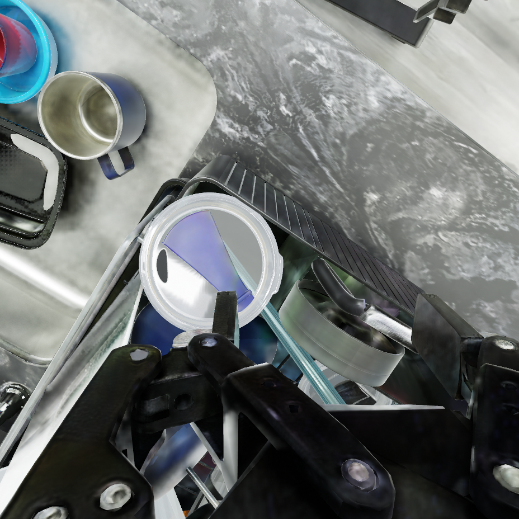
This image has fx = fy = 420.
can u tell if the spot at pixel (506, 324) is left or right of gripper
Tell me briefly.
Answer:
Going by the photo, right.
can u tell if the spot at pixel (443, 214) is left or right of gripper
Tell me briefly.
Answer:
Going by the photo, right.
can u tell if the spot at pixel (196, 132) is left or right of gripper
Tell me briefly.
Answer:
Going by the photo, left.
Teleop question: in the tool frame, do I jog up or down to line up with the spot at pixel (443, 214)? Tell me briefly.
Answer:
Move down.
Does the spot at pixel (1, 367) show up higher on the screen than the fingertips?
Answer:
No.
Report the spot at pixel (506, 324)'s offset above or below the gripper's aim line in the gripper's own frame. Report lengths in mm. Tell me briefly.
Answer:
Shift 139 mm down to line up.
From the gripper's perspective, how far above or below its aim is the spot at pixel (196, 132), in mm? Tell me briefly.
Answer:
Target offset 55 mm up.
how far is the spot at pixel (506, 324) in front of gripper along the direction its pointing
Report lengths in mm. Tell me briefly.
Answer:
I'd say 249 mm.
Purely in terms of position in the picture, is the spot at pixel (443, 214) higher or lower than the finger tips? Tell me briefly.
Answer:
The spot at pixel (443, 214) is higher in the picture.
